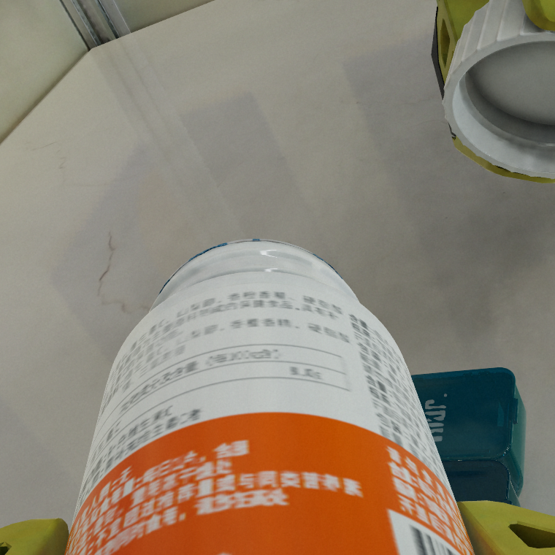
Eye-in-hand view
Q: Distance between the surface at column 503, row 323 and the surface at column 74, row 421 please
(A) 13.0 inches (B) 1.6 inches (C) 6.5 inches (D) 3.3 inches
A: C
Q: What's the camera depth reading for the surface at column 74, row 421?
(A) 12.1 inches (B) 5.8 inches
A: A
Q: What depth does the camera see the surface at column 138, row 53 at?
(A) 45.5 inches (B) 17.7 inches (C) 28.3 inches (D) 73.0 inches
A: C
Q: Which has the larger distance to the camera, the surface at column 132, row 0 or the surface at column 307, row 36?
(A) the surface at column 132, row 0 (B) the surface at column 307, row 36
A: A
